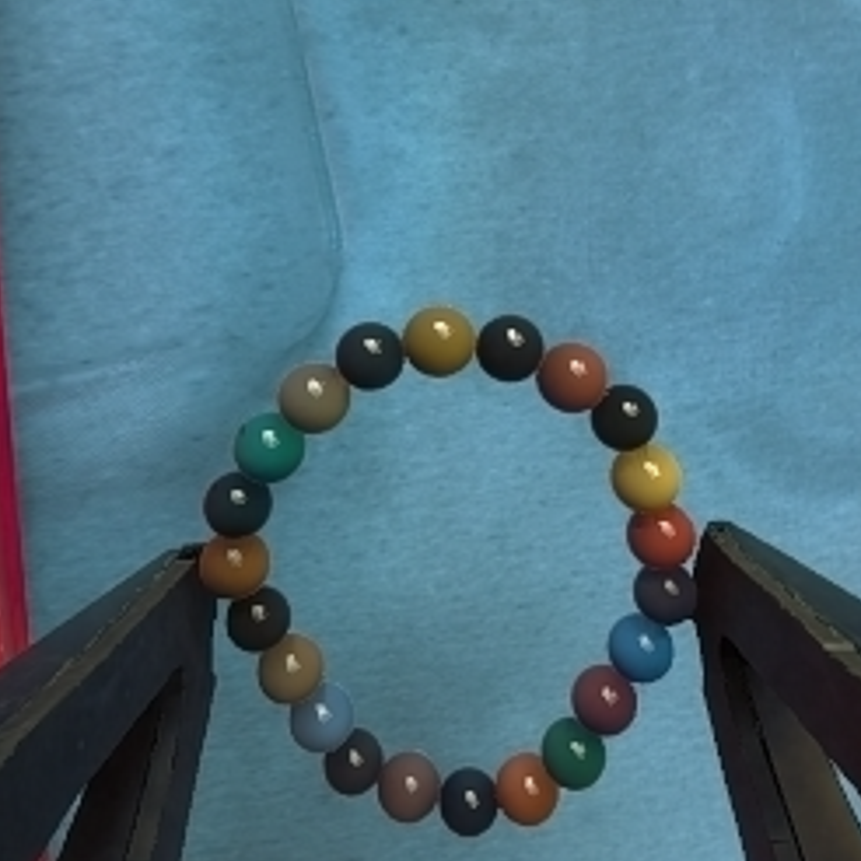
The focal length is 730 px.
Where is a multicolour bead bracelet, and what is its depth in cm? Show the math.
Position in the image: (414, 789)
Edge pixels: (278, 703), (657, 411)
Span in pixels = √((657 − 278)² + (703 − 411)²) = 478 px
Physical span ≈ 5.8 cm
Depth = focal length × physical span / span in pixels = 730 × 5.8 / 478 = 8.9 cm
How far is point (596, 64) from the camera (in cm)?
13.1
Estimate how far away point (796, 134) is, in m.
0.14
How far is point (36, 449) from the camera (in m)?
0.14
